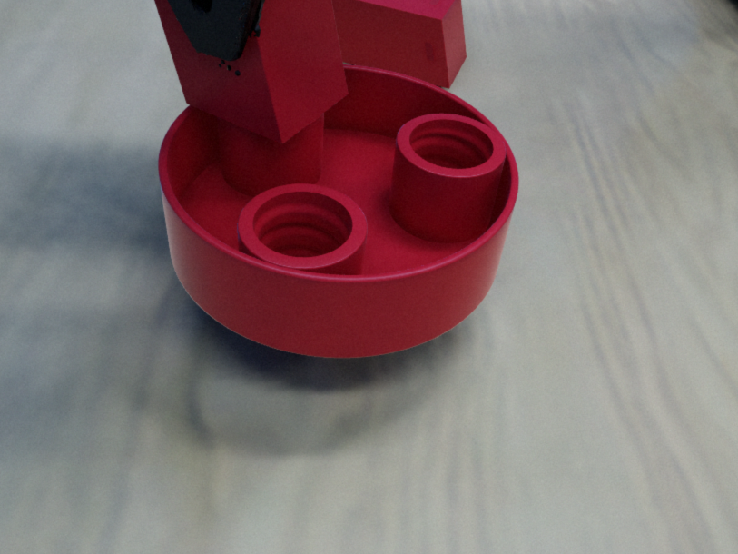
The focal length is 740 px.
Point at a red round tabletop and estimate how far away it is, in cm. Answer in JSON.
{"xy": [382, 232], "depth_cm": 22.6}
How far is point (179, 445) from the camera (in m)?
0.21
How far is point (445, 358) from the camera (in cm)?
23.8
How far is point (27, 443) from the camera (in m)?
0.20
